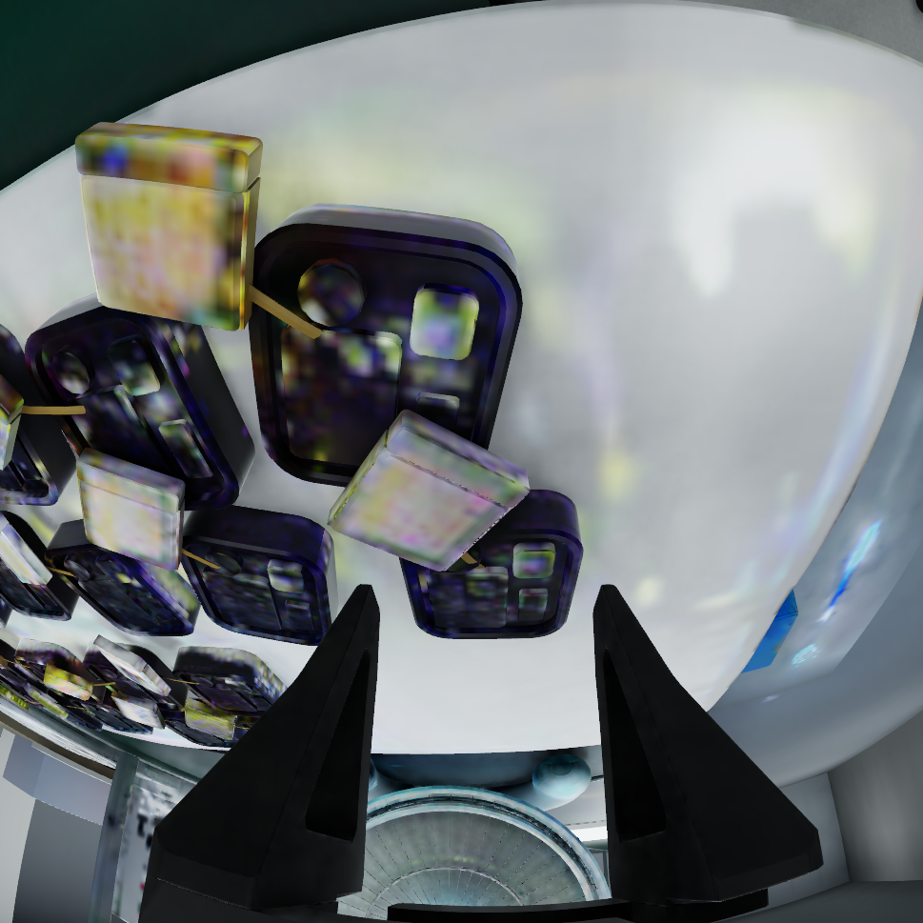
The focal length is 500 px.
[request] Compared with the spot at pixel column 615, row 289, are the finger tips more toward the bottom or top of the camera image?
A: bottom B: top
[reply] A: bottom
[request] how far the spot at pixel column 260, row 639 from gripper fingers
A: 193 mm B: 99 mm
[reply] B: 99 mm
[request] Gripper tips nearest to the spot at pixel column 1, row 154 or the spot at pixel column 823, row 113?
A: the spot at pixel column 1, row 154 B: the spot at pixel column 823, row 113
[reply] B: the spot at pixel column 823, row 113
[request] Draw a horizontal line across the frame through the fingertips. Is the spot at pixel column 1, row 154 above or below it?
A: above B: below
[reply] A: above
